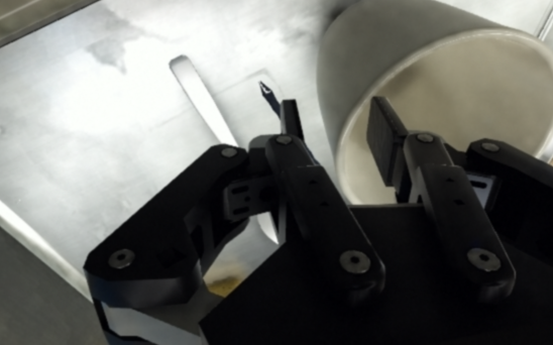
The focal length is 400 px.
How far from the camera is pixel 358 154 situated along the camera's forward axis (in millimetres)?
202

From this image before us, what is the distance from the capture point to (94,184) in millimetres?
252

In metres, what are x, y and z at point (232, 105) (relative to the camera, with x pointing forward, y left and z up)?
(0.234, 0.026, 0.040)

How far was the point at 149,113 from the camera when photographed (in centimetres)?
22.8

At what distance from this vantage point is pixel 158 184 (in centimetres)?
26.2

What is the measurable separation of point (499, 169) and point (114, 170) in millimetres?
213

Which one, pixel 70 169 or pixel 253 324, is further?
pixel 70 169

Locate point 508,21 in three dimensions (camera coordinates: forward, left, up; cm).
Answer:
(22.6, -13.5, 8.8)

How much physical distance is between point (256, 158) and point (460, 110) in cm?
12.9

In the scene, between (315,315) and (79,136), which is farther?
(79,136)

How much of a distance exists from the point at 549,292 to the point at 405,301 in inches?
1.17

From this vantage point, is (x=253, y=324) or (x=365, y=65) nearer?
(x=253, y=324)

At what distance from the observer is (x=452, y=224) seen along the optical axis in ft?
0.284

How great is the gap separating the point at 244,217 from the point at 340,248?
54 millimetres

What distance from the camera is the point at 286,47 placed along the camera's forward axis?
21.6 cm

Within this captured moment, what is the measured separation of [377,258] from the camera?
0.078 meters

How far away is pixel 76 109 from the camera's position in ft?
0.718
